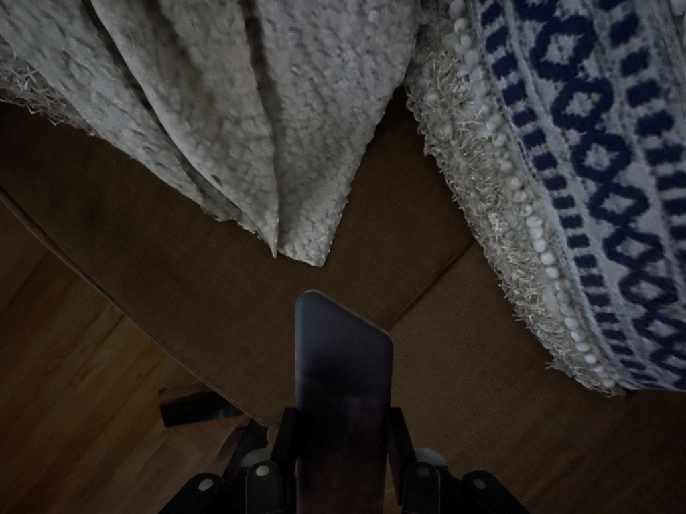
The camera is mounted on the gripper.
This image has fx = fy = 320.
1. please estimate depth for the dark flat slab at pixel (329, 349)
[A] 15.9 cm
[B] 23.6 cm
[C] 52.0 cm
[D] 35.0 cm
A
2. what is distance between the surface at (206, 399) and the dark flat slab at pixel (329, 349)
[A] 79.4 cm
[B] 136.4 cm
A
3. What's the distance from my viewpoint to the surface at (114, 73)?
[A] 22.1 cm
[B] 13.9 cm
A
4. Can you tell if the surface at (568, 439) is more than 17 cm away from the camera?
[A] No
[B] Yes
B
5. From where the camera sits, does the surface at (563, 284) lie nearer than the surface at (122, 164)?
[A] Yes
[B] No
A
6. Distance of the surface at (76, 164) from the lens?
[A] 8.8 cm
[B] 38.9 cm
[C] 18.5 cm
B
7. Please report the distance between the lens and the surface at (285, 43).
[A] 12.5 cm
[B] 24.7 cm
B
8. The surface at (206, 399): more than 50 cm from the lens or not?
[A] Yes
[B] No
A
